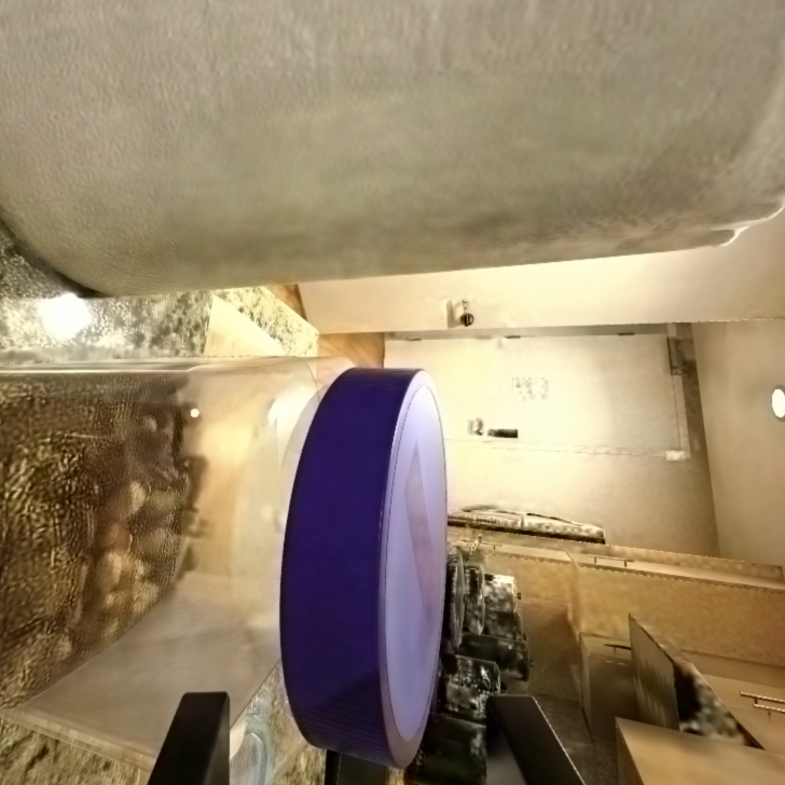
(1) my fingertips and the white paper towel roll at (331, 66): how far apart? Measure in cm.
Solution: 15.6
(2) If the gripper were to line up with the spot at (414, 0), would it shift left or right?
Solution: right
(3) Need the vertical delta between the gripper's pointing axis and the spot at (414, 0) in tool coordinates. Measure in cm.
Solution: 15.4 up
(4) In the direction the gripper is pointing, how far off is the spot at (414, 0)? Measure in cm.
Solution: 4.4
